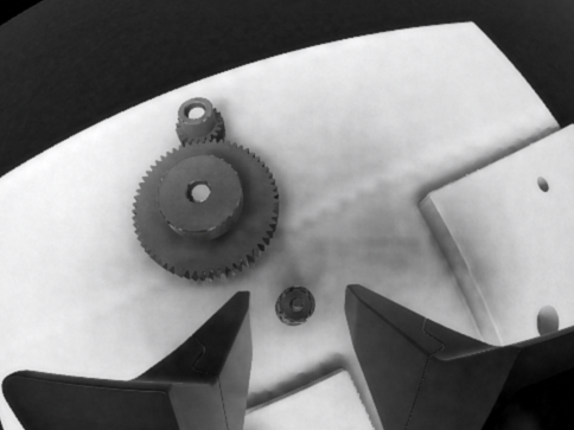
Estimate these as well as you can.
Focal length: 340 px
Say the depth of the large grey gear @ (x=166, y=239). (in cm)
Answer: 13.3
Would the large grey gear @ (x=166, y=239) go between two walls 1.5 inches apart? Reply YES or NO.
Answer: NO
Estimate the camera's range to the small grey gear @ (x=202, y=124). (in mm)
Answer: 139
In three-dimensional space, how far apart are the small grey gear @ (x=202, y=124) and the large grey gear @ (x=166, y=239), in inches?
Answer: 2.0
